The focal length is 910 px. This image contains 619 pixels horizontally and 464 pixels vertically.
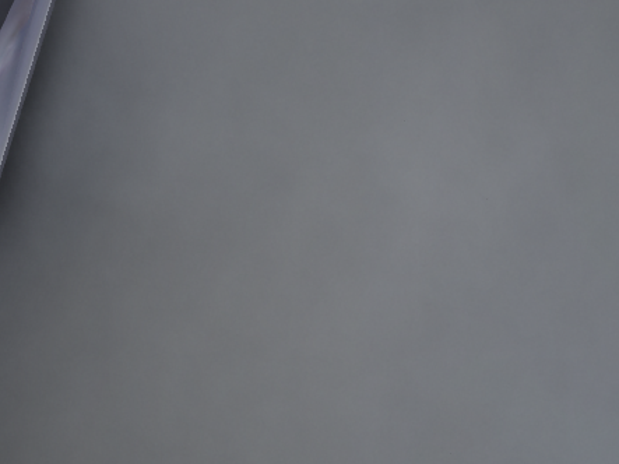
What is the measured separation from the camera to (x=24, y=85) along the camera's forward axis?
0.134m

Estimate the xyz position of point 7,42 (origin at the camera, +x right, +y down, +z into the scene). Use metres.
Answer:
(-0.053, -0.033, 0.164)

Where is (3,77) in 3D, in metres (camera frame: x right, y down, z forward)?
(-0.052, -0.026, 0.159)

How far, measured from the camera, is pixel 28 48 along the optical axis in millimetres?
144

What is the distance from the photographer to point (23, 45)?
156 millimetres

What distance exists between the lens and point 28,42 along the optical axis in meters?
0.147

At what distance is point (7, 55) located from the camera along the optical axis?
0.162 metres

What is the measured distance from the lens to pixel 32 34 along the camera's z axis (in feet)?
0.471

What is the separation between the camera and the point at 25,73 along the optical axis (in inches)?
5.40

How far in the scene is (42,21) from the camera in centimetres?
13.4

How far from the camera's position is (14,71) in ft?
0.509

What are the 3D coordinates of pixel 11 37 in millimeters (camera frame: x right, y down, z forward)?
(-52, -34, 164)

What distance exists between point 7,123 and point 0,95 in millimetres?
14
